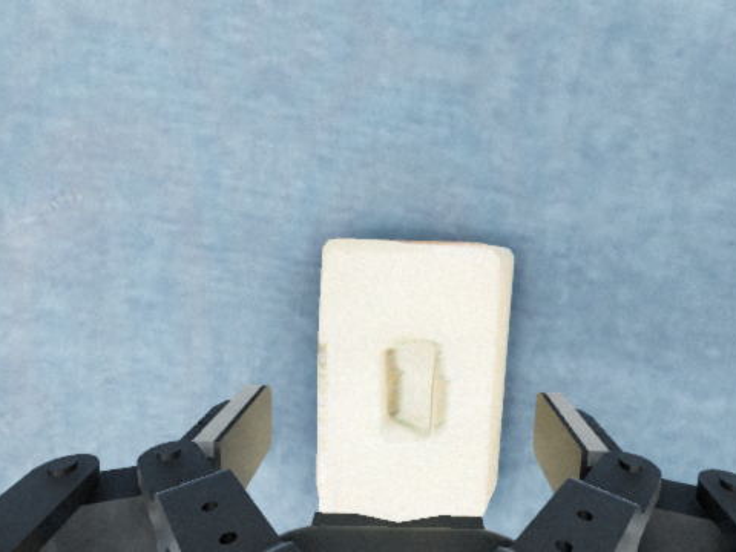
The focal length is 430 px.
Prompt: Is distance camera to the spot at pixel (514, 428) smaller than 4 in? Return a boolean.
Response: False

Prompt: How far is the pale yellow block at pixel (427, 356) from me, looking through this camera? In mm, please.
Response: 174 mm from the camera.

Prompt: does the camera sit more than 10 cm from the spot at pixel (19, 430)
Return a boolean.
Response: True

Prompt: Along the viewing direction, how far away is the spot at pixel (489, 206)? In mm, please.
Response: Estimated at 175 mm.

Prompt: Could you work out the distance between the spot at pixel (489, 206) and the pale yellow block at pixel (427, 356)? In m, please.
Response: Close to 0.067 m.

